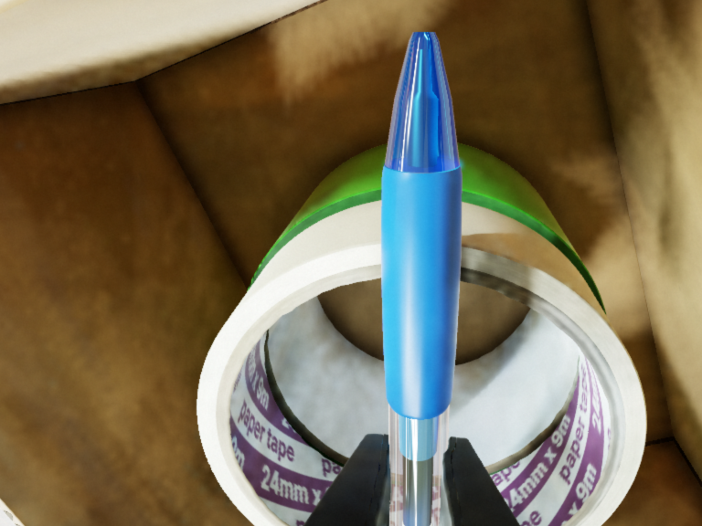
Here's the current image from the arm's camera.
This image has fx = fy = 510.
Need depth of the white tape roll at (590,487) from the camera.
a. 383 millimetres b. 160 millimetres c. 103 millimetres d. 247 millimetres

c

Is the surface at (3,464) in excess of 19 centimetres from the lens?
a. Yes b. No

b

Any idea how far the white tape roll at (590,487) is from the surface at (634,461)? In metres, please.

0.011 metres

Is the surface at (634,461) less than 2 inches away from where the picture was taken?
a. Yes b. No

b

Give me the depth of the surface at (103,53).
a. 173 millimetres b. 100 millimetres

b

